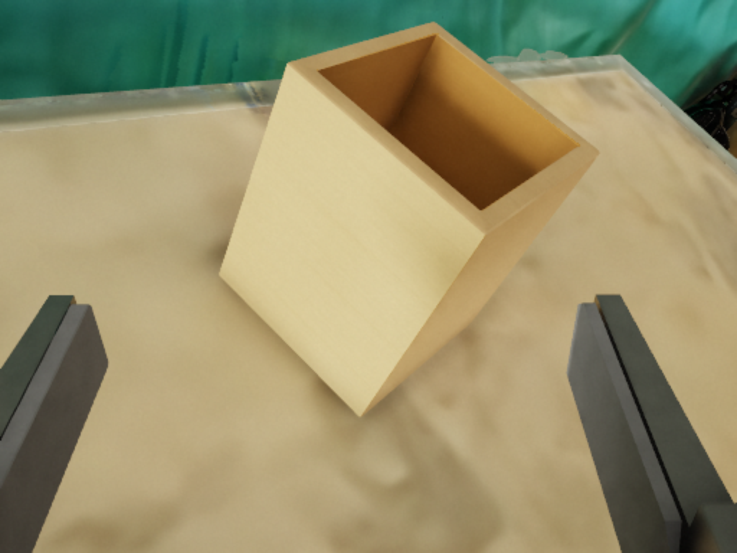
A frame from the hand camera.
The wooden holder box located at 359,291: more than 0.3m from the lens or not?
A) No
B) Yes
A
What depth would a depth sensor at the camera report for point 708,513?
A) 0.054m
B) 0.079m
B
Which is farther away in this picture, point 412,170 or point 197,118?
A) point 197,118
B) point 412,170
A
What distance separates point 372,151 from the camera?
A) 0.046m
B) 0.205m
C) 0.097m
B
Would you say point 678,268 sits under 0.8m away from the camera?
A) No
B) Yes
B
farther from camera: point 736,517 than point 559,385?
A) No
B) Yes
A
